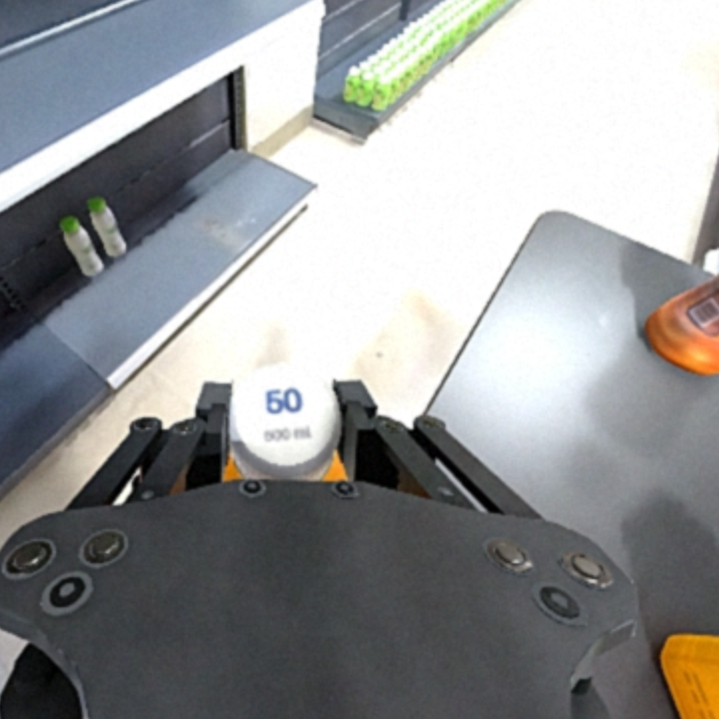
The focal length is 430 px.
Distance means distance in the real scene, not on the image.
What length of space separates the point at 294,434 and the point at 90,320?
1110mm

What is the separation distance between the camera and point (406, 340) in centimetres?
131.4

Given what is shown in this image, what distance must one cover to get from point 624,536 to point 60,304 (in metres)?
1.170

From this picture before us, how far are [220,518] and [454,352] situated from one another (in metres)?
1.287

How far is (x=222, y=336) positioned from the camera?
1.189m

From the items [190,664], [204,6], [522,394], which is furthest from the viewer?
[204,6]

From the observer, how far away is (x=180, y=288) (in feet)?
3.513

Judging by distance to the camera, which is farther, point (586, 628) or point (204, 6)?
point (204, 6)

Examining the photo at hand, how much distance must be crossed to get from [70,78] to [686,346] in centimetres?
91.4

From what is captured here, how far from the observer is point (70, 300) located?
3.252 ft

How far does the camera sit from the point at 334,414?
0.408 feet

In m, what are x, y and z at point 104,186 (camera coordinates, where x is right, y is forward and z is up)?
(-0.694, 0.955, 0.470)

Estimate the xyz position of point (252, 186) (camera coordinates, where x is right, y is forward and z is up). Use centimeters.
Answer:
(-36.4, 128.4, 58.7)

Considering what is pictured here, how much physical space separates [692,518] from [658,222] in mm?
1683

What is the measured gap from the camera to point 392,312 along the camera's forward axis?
4.419 feet

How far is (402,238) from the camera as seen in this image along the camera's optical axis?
1.489 m

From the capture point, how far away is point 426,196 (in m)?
1.607

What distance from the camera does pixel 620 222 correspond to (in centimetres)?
171.6

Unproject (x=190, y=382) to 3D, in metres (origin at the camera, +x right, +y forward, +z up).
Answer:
(-0.470, 1.113, -0.048)

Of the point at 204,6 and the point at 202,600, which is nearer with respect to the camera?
the point at 202,600

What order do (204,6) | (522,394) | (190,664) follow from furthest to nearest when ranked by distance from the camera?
(204,6) → (522,394) → (190,664)

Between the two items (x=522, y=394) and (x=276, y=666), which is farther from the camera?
(x=522, y=394)

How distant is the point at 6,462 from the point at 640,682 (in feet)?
3.415
